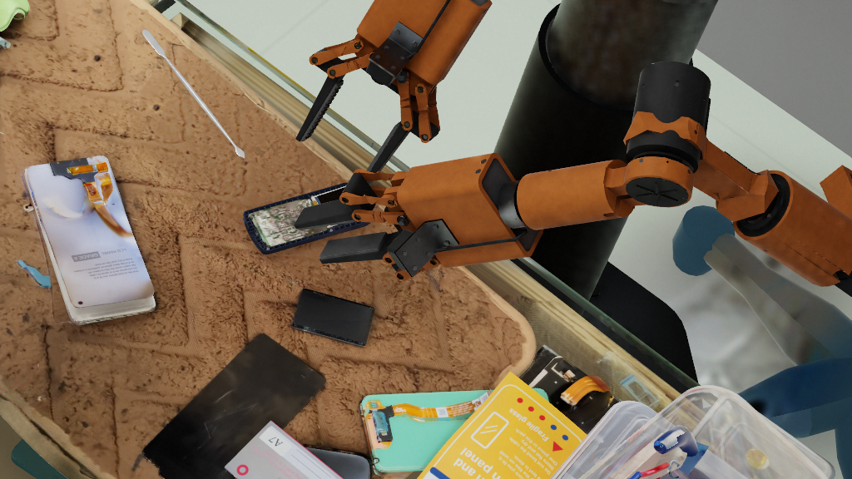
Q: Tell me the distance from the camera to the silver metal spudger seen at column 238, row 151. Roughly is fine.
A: About 2.1 meters.
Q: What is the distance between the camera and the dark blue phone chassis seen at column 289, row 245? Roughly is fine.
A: About 2.0 meters.
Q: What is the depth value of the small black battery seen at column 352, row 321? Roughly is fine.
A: About 2.0 meters.
